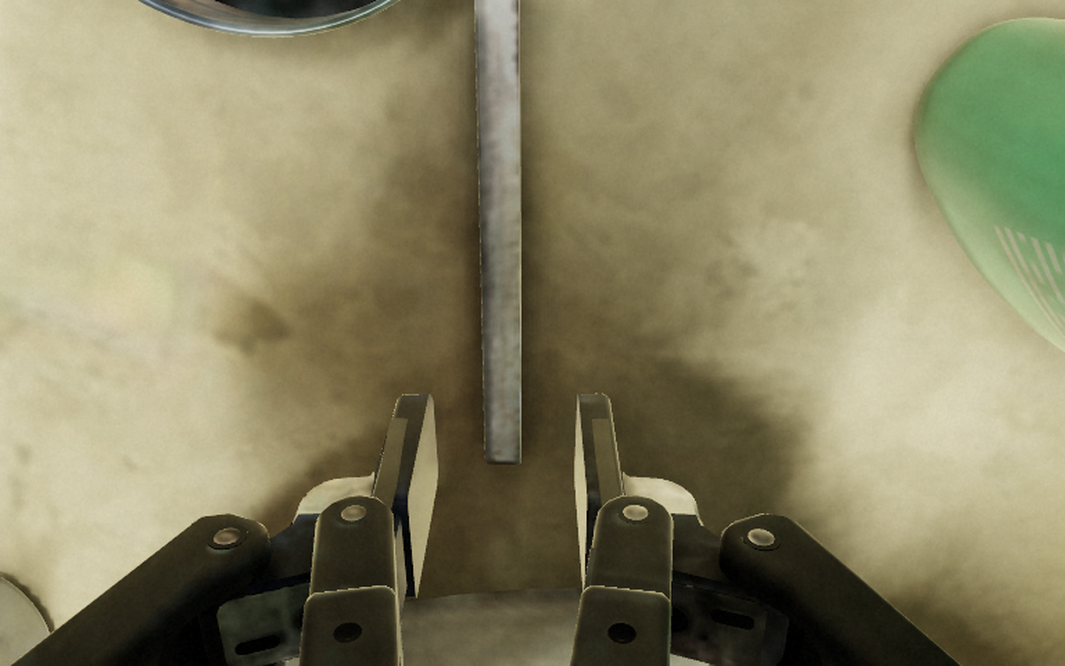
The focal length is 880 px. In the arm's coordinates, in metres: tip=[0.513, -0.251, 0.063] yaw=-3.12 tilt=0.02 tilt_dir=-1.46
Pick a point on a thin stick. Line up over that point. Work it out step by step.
Thin stick: pixel (492, 144)
Spot straight below the gripper: (507, 381)
Error right in the image ≈ -0.003 m
Error up in the image ≈ 0.055 m
Image right, in the arm's axes = (cos(yaw), sin(yaw)) = (cos(-3.12), sin(-3.12)) = (-1.000, -0.022)
Image up, in the arm's axes = (-sin(yaw), cos(yaw)) = (0.022, -1.000)
Move = error right · image right + error up · image up = -0.003 · (-1.000, -0.022) + 0.055 · (0.022, -1.000) = (0.004, -0.055) m
Target = tip + move = (0.513, -0.251) + (0.004, -0.055) = (0.517, -0.306) m
Distance to move = √(0.004² + (-0.055)²) = 0.055 m
Lined up to begin with (within 0.02 m)? 0.055 ≥ 0.02, so no
